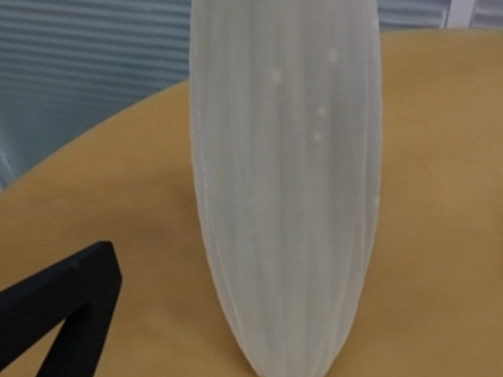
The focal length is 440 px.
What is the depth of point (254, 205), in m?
0.14
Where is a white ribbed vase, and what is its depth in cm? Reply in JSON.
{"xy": [267, 35], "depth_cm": 11.0}
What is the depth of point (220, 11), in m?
0.11
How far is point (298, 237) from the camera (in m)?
0.14
